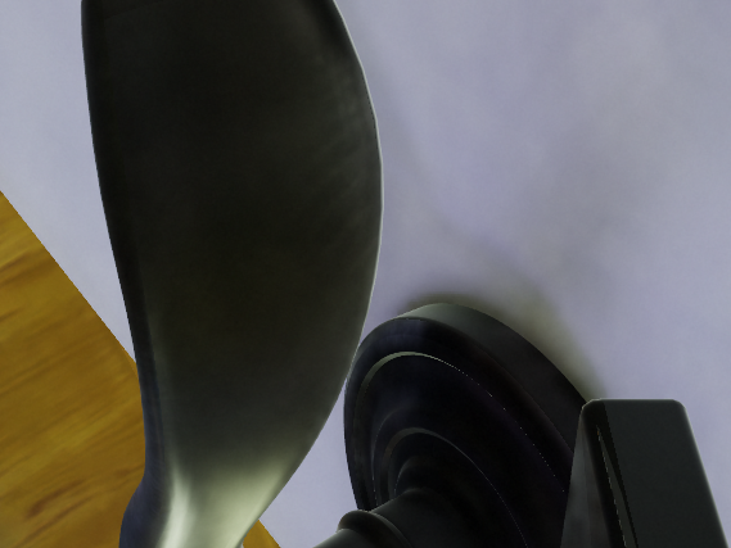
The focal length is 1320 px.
Q: Which is the closer of the two, the spot at pixel (x=301, y=126) or the spot at pixel (x=540, y=457)?
1: the spot at pixel (x=540, y=457) 2: the spot at pixel (x=301, y=126)
A: 2
Q: Please determine how far apart the spot at pixel (x=204, y=177) and the spot at pixel (x=301, y=126) are.
A: 9 millimeters.
Q: How far is it from the spot at pixel (x=82, y=0) over to the spot at pixel (x=262, y=245)?
A: 24 millimeters.
Q: How far is the spot at pixel (x=655, y=67) beyond the spot at pixel (x=204, y=177) as seen from the camera?
1: 19 millimeters 2: 60 millimeters 3: 34 millimeters 4: 11 millimeters
A: 3
Q: If I drew a straight line from the spot at pixel (x=655, y=67) to the spot at pixel (x=540, y=457), how long would it be?
1: 97 millimeters 2: 178 millimeters 3: 29 millimeters 4: 53 millimeters
A: 4
Q: Is the spot at pixel (x=82, y=0) more in the foreground than the spot at pixel (x=612, y=320)?
1: No 2: Yes
A: 2
Q: distance camera the spot at pixel (x=262, y=245)
1: 18 millimeters 2: 32 millimeters 3: 58 millimeters 4: 104 millimeters
A: 4
